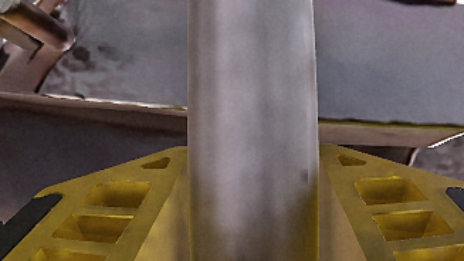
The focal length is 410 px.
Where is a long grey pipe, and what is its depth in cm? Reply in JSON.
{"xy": [237, 258], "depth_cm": 7.0}
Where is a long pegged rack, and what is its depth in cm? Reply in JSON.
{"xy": [13, 21], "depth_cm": 10.6}
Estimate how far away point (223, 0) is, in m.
0.077
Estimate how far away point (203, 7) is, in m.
0.079
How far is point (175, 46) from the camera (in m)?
0.136
